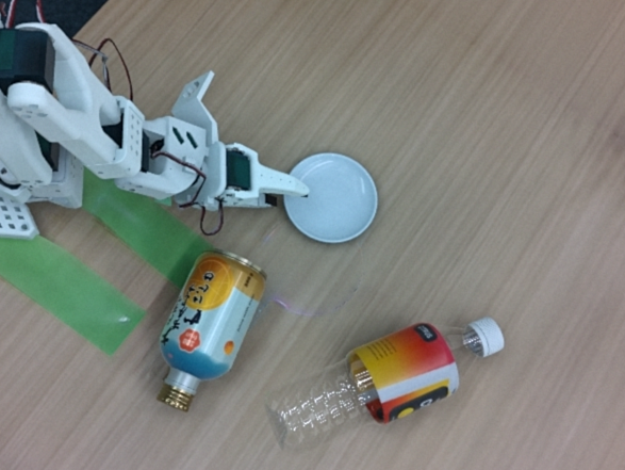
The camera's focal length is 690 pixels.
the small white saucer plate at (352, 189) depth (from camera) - 67 cm.
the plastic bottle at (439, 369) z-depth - 56 cm.
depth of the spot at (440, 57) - 73 cm.
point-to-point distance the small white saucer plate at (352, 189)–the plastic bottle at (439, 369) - 20 cm.
